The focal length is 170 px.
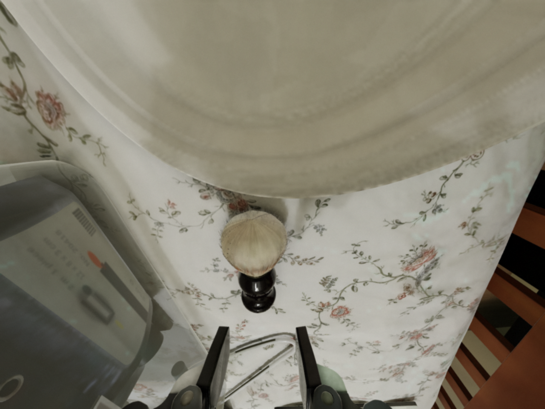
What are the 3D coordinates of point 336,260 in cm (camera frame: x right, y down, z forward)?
(6.5, 5.8, 17.9)

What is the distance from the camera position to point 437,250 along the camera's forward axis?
18.0 centimetres

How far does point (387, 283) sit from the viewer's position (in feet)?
0.612

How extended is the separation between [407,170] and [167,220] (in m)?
0.186

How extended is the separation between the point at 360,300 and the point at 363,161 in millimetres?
202

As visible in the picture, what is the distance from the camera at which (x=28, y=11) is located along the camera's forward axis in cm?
7.8

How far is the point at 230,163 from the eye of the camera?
0.088 meters

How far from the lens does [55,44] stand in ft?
0.273

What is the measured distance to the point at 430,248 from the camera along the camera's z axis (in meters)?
0.174

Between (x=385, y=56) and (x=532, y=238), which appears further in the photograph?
(x=532, y=238)

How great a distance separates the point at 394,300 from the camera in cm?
19.9

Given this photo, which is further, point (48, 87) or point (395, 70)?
point (48, 87)

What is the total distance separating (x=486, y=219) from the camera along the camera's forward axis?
0.169 m

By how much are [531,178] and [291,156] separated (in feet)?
0.737

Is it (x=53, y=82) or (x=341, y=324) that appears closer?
(x=53, y=82)

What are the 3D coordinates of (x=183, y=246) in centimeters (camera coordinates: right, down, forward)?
(-9.4, 4.4, 18.3)

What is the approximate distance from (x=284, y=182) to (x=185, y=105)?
0.228 ft
